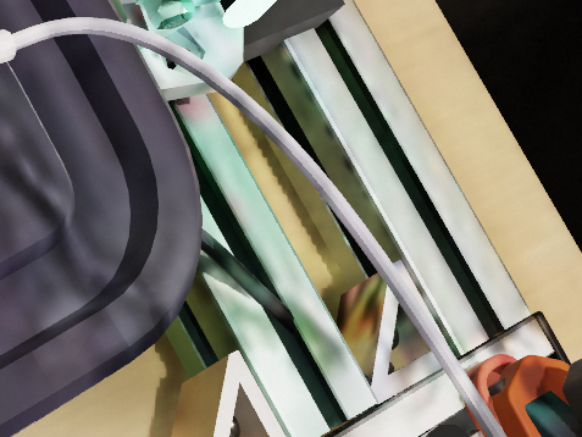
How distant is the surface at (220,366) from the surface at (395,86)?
approximately 13.0 cm
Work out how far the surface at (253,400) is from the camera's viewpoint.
approximately 73.0 cm
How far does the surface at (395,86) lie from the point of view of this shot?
approximately 80.5 cm
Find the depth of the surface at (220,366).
approximately 73.4 cm
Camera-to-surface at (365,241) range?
approximately 48.5 cm
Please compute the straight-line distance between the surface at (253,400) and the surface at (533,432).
approximately 9.5 cm
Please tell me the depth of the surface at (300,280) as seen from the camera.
approximately 75.4 cm
